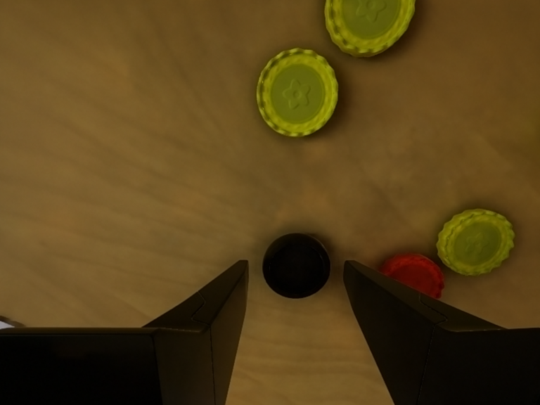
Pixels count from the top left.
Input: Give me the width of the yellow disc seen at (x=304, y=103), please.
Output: Roughly 3.2 cm.
